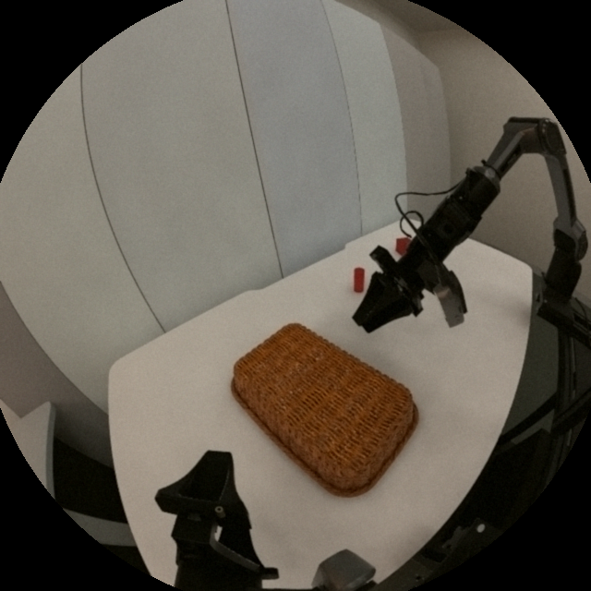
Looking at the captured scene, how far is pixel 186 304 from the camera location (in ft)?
1.702

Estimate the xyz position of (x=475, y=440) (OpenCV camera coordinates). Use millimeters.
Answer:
(273, 220, 197)

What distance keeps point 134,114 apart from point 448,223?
625mm

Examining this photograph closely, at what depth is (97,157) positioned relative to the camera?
251 mm

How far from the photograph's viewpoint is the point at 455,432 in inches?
8.66

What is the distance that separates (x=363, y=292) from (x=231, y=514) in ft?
1.700

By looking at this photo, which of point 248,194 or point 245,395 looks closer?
point 245,395

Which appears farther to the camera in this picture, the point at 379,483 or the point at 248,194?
the point at 248,194

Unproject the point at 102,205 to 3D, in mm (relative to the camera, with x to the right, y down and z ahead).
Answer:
(-412, -192, 305)

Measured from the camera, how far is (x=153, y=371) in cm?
40.0

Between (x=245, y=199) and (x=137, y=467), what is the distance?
62.7 centimetres

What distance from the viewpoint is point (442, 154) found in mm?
1008

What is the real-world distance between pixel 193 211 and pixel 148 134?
22.1 cm

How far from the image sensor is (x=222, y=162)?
0.427 meters

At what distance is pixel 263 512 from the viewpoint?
0.597 feet

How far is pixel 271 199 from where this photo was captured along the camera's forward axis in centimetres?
54.4

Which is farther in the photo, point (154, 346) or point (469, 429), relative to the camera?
point (154, 346)
